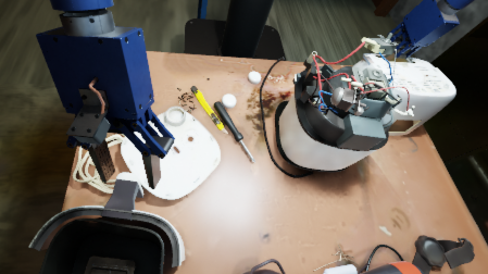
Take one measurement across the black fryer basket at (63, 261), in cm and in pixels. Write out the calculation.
Physical size ~ 21.3 cm
Edges: (29, 247), (183, 247)
Apparent size = 183 - 29 = 154 px
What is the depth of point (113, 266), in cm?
43.2
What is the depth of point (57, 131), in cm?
122.8
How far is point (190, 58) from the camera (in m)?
0.722
